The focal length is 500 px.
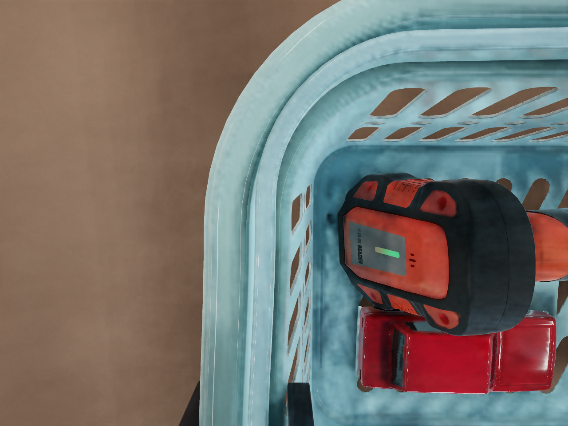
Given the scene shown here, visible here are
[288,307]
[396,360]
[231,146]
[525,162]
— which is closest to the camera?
[231,146]

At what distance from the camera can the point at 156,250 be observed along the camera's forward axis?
340 mm

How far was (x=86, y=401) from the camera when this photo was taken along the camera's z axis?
0.35m

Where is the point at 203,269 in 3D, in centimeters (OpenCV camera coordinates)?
(-5.5, 3.8, 34.2)

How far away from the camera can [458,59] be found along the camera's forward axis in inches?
4.82

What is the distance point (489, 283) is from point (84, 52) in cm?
28.0

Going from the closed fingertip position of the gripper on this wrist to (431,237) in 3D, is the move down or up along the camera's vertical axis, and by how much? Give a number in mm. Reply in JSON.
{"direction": "up", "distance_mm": 52}

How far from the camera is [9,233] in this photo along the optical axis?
0.34 meters

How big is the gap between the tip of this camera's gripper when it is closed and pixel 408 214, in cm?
11.8

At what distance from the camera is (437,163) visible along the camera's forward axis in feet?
0.95

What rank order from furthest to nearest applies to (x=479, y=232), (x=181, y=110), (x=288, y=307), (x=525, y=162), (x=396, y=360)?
1. (x=181, y=110)
2. (x=525, y=162)
3. (x=396, y=360)
4. (x=479, y=232)
5. (x=288, y=307)

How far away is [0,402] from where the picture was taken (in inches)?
13.78

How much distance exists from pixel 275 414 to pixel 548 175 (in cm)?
23.0

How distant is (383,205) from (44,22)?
24.7 cm

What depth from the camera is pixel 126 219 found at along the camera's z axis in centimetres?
33.8

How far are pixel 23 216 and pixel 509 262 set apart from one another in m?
0.30

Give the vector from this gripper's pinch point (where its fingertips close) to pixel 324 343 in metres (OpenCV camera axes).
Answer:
(0.033, 0.016, 0.148)

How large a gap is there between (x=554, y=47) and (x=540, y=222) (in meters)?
0.13

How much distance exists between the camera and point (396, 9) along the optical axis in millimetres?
112

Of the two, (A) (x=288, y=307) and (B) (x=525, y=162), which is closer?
(A) (x=288, y=307)

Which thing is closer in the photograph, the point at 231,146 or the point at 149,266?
the point at 231,146

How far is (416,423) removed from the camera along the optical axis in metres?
0.30

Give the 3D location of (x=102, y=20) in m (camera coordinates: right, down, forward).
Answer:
(-0.117, -0.124, 0.324)

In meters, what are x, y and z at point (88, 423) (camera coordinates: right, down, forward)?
(-0.137, 0.148, 0.353)

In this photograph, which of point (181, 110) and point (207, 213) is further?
point (181, 110)

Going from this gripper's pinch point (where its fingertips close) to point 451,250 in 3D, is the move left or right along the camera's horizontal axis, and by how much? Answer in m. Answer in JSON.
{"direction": "right", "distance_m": 0.077}

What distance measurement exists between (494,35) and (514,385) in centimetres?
22.8
